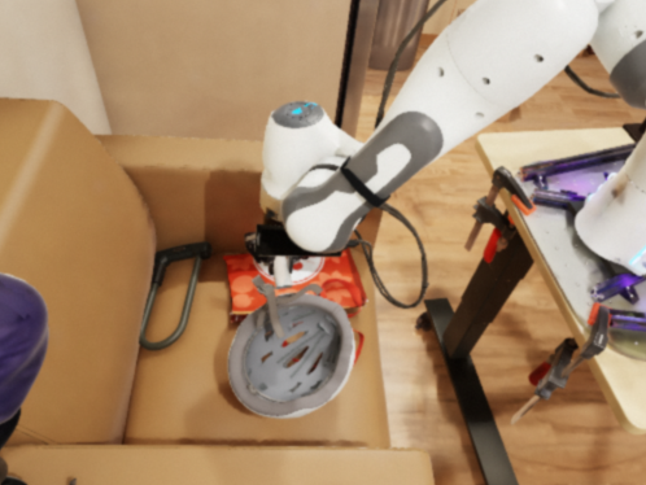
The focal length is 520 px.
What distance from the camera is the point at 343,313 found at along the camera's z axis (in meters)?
0.973

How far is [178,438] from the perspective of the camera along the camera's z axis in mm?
955

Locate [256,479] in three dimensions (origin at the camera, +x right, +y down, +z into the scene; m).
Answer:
(-0.090, 0.318, 0.695)

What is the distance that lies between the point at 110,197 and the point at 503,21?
2.521ft

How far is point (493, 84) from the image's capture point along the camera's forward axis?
1.634 ft

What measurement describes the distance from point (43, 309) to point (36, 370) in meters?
0.078

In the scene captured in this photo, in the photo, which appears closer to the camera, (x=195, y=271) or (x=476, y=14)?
(x=476, y=14)

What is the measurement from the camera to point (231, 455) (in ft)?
2.337

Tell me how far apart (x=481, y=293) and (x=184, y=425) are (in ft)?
2.484

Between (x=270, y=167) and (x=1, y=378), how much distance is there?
41.5 centimetres

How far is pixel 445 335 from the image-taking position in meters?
1.536

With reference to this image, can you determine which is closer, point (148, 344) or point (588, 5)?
point (588, 5)

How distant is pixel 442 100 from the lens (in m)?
0.526

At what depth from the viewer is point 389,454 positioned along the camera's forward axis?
73.4 centimetres

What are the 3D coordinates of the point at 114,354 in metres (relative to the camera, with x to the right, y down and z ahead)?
(-0.365, 0.196, 0.907)

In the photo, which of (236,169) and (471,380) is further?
(471,380)

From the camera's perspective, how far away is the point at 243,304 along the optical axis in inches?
42.95
